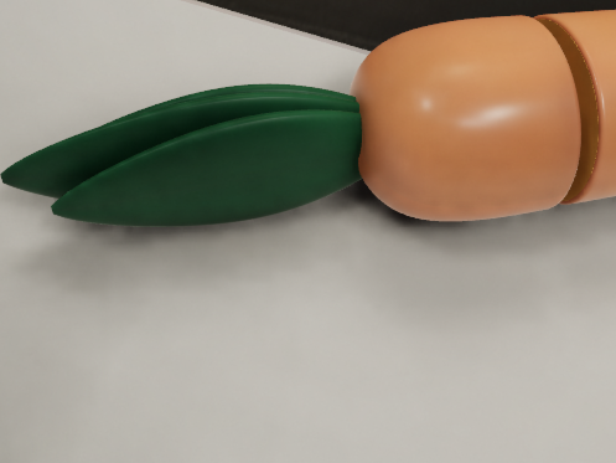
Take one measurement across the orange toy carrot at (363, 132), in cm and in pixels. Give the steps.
Real size ~ 9.9 cm
Edges: (1, 178), (578, 106)
Size in pixels = sqrt((578 - 1)**2 + (178 - 106)**2) = 581 px
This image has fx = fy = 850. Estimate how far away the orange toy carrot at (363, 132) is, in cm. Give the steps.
Distance = focal length * real size / size in pixels = 850 * 9.9 / 581 = 14.5 cm
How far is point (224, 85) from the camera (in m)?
0.183
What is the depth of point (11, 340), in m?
0.147
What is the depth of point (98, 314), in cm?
15.1
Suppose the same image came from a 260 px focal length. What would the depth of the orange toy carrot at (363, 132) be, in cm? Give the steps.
Distance = focal length * real size / size in pixels = 260 * 9.9 / 581 = 4.4 cm
